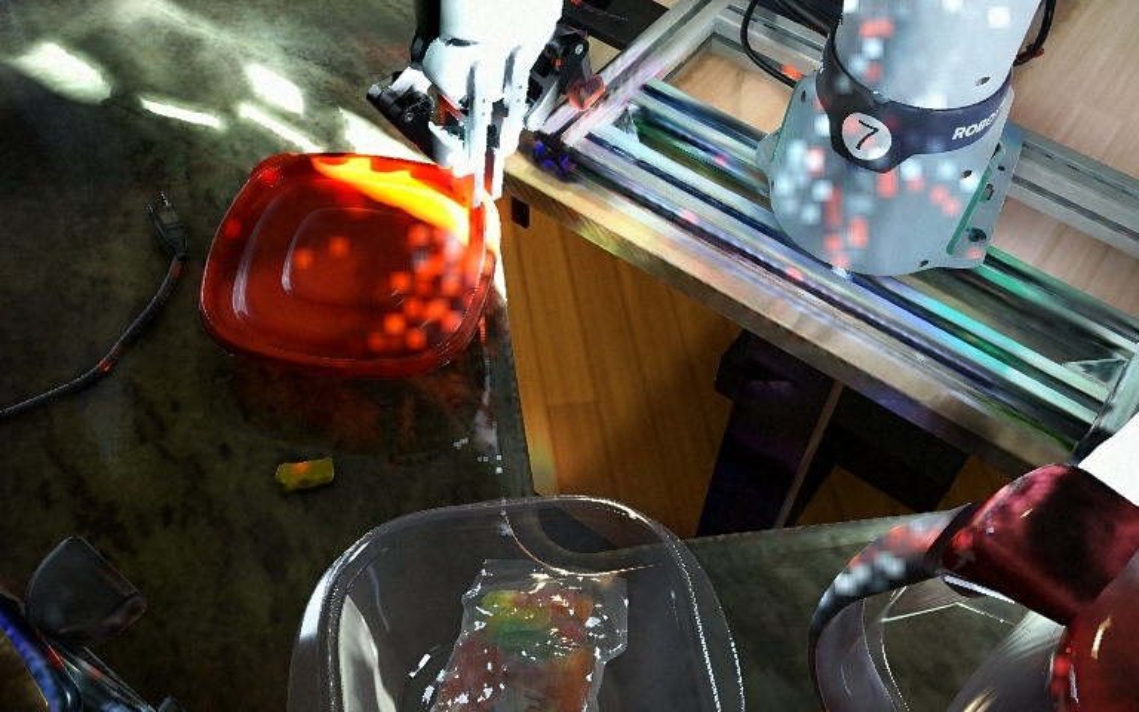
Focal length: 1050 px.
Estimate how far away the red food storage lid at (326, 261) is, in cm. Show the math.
True span ~ 15.9 cm
Edge pixels: (212, 242), (490, 288)
Span in the image = sqrt((490 - 212)**2 + (288 - 242)**2) = 282 px
Distance = focal length * true span / span in the image = 1050 * 15.9 / 282 = 59.2 cm
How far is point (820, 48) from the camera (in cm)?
90.5
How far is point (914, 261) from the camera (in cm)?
74.4
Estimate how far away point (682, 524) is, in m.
1.568
